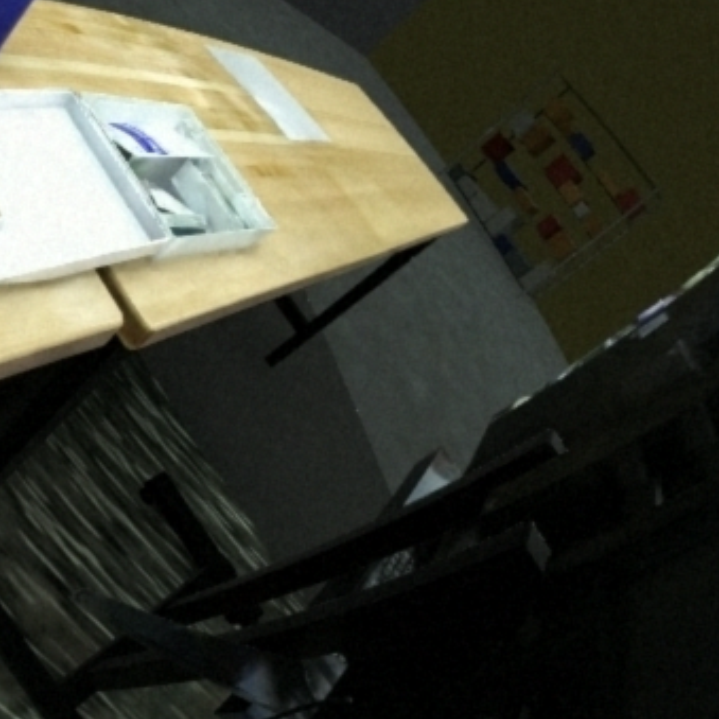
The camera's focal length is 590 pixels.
Which is nearer to us in this shot, the white open box at column 34, row 191 or pixel column 382, row 202? white open box at column 34, row 191
Check whether the distance from the camera to pixel column 187, row 73 is below 20 inches. True or false? False.
Tell me the distance from the viewpoint to pixel column 189, row 609. [inches] 47.2
Give me the depth of pixel column 238, row 204. [inches] 27.6
Pixel column 274, row 584 is how far from the camera, in inches? 42.1
distance from camera to pixel column 75, row 367, in inches? 23.6
Guess how far pixel column 257, row 611 is from the lens. [inches] 57.5
